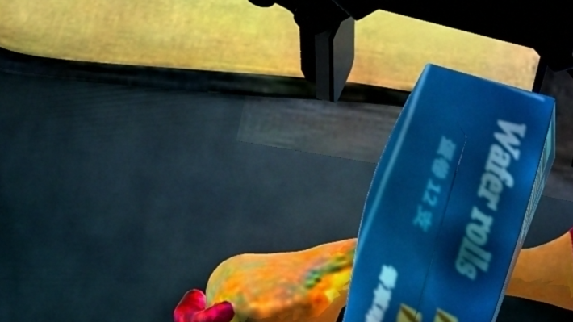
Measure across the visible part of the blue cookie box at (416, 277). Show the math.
Real span: about 5.6 cm
Opposite edges: (354, 255), (500, 307)
Span in pixels = sqrt((500 - 354)^2 + (307 - 255)^2) = 155 px
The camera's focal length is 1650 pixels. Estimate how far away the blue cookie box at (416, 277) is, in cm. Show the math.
Distance = focal length * real span / span in pixels = 1650 * 5.6 / 155 = 59.6 cm
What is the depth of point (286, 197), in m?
0.709
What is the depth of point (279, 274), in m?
0.639
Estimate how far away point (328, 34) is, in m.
0.551
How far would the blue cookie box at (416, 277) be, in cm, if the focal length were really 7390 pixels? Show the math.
Distance = focal length * real span / span in pixels = 7390 * 5.6 / 155 = 267.0 cm
